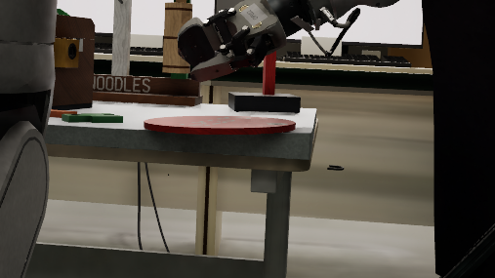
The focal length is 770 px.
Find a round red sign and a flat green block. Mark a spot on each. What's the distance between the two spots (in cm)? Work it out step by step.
Round red sign: pixel (265, 125), depth: about 82.8 cm
Flat green block: pixel (107, 116), depth: about 90.3 cm
Difference across the image: about 18.2 cm
Depth difference = 90.3 - 82.8 = 7.5 cm
Straight-line distance = sqrt(difference across the image^2 + depth difference^2) = sqrt(18.2^2 + 7.5^2) = 19.7 cm
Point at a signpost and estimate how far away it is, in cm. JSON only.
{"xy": [239, 104], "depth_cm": 115.1}
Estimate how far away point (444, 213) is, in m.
2.00
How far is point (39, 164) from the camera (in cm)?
70.2
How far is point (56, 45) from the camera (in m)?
1.02
